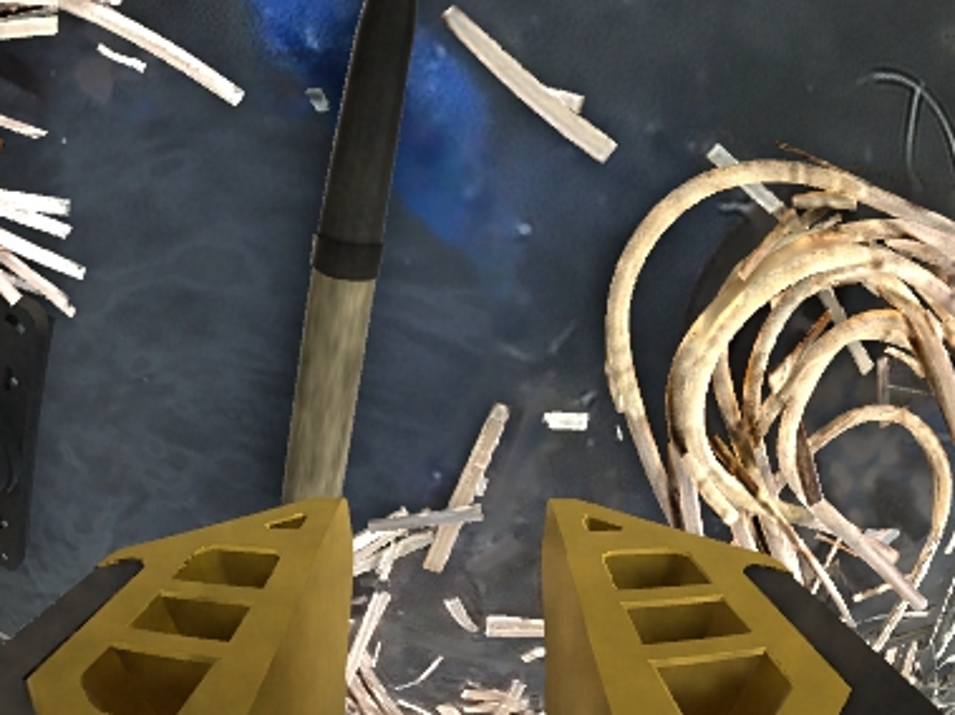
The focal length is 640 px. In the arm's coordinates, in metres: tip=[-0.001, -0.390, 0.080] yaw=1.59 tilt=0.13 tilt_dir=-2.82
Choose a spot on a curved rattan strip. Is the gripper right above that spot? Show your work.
Curved rattan strip: pixel (910, 270)
Spot straight below the gripper: (474, 248)
Gap right in the picture ≈ 0.171 m
Gap up in the picture ≈ 0.011 m, ignoring height (the point only appears below the landing spot because of the viewpoint)
Picture right, in the arm's axes = (cos(yaw), sin(yaw)) = (cos(1.59), sin(1.59)) = (-0.019, 1.000)
Picture up, in the arm's axes = (-sin(yaw), cos(yaw)) = (-1.000, -0.019)
Move = gap right · picture right + gap up · picture up = 0.171 · (-0.019, 1.000) + 0.011 · (-1.000, -0.019) = (-0.014, 0.171) m
Target = tip + move = (-0.001, -0.390) + (-0.014, 0.171) = (-0.015, -0.219) m
Distance to move = √((-0.014)² + 0.171²) = 0.172 m
Lined up (within 0.02 m)? 0.172 ≥ 0.02, so no
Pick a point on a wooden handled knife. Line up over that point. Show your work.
Wooden handled knife: pixel (318, 454)
Spot straight below the gripper: (474, 248)
Gap right in the picture ≈ -0.065 m
Gap up in the picture ≈ -0.082 m
Picture right, in the arm's axes = (cos(yaw), sin(yaw)) = (cos(1.59), sin(1.59)) = (-0.019, 1.000)
Picture up, in the arm's axes = (-sin(yaw), cos(yaw)) = (-1.000, -0.019)
Move = gap right · picture right + gap up · picture up = -0.065 · (-0.019, 1.000) + (-0.082) · (-1.000, -0.019) = (0.083, -0.063) m
Target = tip + move = (-0.001, -0.390) + (0.083, -0.063) = (0.082, -0.453) m
Distance to move = √(0.083² + (-0.063)²) = 0.104 m
Lined up already (within 0.02 m)? 0.104 ≥ 0.02, so no
